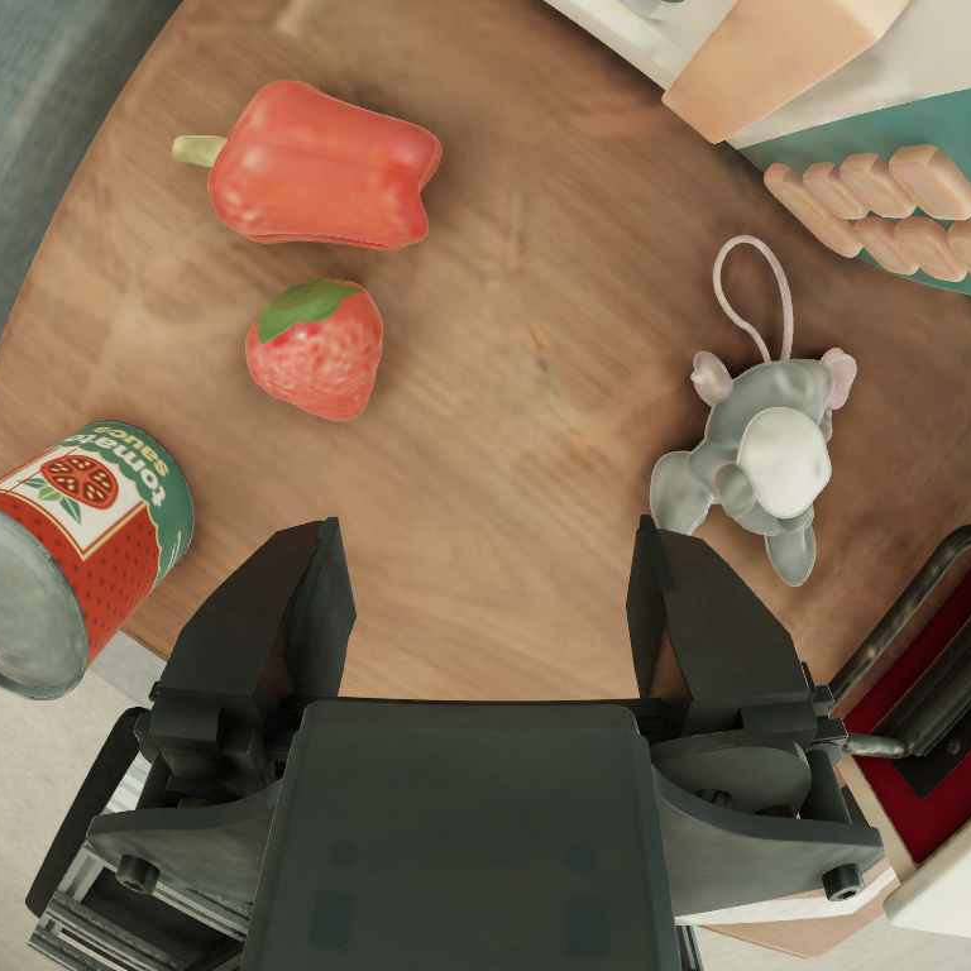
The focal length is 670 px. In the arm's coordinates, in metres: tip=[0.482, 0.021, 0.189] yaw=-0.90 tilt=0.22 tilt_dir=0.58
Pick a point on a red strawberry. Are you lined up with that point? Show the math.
Red strawberry: pixel (315, 338)
Where the gripper would land: (492, 417)
Error right in the picture ≈ -0.046 m
Error up in the picture ≈ 0.032 m
Picture right, in the arm's axes = (cos(yaw), sin(yaw)) = (cos(-0.90), sin(-0.90)) = (0.622, -0.783)
Picture up, in the arm's axes = (-sin(yaw), cos(yaw)) = (0.783, 0.622)
Move = error right * picture right + error up * picture up = -0.046 * (0.622, -0.783) + 0.032 * (0.783, 0.622) = (-0.004, 0.056) m
Target = tip + move = (0.482, 0.021) + (-0.004, 0.056) = (0.478, 0.077) m
Length of the move = sqrt((-0.004)^2 + 0.056^2) = 0.056 m
Lined up (within 0.02 m)? 0.056 >= 0.02, so no
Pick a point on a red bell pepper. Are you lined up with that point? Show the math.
Red bell pepper: pixel (319, 159)
Where the gripper would land: (492, 417)
Error right in the picture ≈ -0.043 m
Error up in the picture ≈ 0.079 m
Picture right, in the arm's axes = (cos(yaw), sin(yaw)) = (cos(-0.90), sin(-0.90)) = (0.622, -0.783)
Picture up, in the arm's axes = (-sin(yaw), cos(yaw)) = (0.783, 0.622)
Move = error right * picture right + error up * picture up = -0.043 * (0.622, -0.783) + 0.079 * (0.783, 0.622) = (0.035, 0.083) m
Target = tip + move = (0.482, 0.021) + (0.035, 0.083) = (0.517, 0.104) m
Length of the move = sqrt(0.035^2 + 0.083^2) = 0.090 m
Lined up (within 0.02 m)? 0.090 >= 0.02, so no
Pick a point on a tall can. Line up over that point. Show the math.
Tall can: pixel (28, 611)
Where the gripper would land: (492, 417)
Error right in the picture ≈ -0.131 m
Error up in the picture ≈ -0.031 m
Picture right, in the arm's axes = (cos(yaw), sin(yaw)) = (cos(-0.90), sin(-0.90)) = (0.622, -0.783)
Picture up, in the arm's axes = (-sin(yaw), cos(yaw)) = (0.783, 0.622)
Move = error right * picture right + error up * picture up = -0.131 * (0.622, -0.783) + (-0.031) * (0.783, 0.622) = (-0.106, 0.083) m
Target = tip + move = (0.482, 0.021) + (-0.106, 0.083) = (0.376, 0.104) m
Length of the move = sqrt((-0.106)^2 + 0.083^2) = 0.135 m
Lined up already (within 0.02 m)? 0.135 >= 0.02, so no
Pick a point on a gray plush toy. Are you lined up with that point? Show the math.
Gray plush toy: pixel (757, 425)
Where the gripper would land: (492, 417)
Error right in the picture ≈ 0.076 m
Error up in the picture ≈ 0.007 m
Picture right, in the arm's axes = (cos(yaw), sin(yaw)) = (cos(-0.90), sin(-0.90)) = (0.622, -0.783)
Picture up, in the arm's axes = (-sin(yaw), cos(yaw)) = (0.783, 0.622)
Move = error right * picture right + error up * picture up = 0.076 * (0.622, -0.783) + 0.007 * (0.783, 0.622) = (0.053, -0.055) m
Target = tip + move = (0.482, 0.021) + (0.053, -0.055) = (0.535, -0.034) m
Length of the move = sqrt(0.053^2 + (-0.055)^2) = 0.076 m
Lined up (within 0.02 m)? 0.076 >= 0.02, so no
